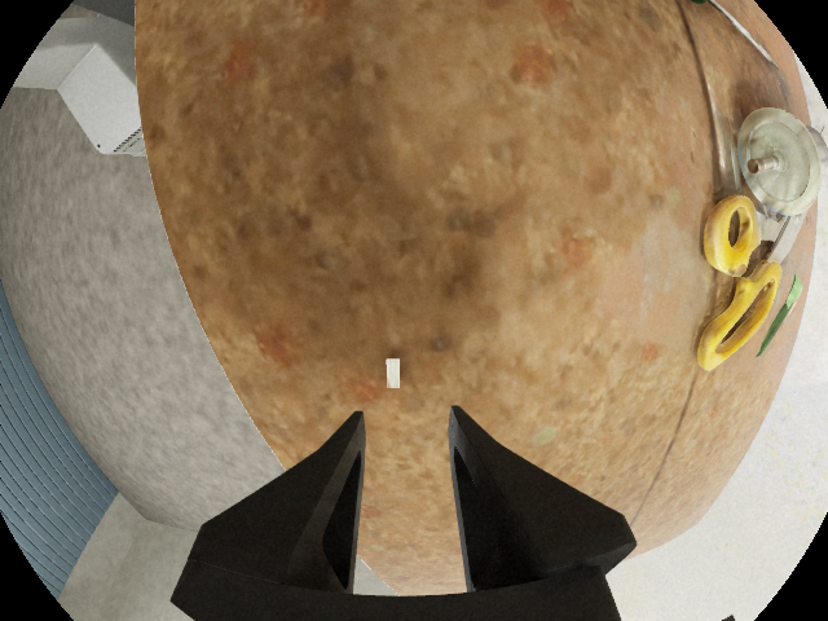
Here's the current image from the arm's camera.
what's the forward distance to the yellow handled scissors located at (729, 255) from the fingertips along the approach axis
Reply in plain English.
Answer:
Roughly 1.9 centimeters.
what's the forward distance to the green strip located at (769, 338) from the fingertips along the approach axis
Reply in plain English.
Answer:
Roughly 2.4 centimeters.
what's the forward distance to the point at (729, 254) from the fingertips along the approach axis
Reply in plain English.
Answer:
Roughly 1.9 centimeters.
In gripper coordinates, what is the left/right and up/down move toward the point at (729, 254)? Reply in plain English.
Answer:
It's 17.2 centimeters right and 6.7 centimeters up in the gripper's frame.
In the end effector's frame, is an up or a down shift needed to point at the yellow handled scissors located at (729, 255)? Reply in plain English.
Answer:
Move up.
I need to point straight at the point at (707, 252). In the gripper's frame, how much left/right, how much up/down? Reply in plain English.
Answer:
Go 15.8 centimeters right and 6.5 centimeters up.
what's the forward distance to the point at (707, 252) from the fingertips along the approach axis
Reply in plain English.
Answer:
Roughly 2.6 centimeters.
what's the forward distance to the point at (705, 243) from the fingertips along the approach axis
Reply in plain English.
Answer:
Roughly 2.7 centimeters.
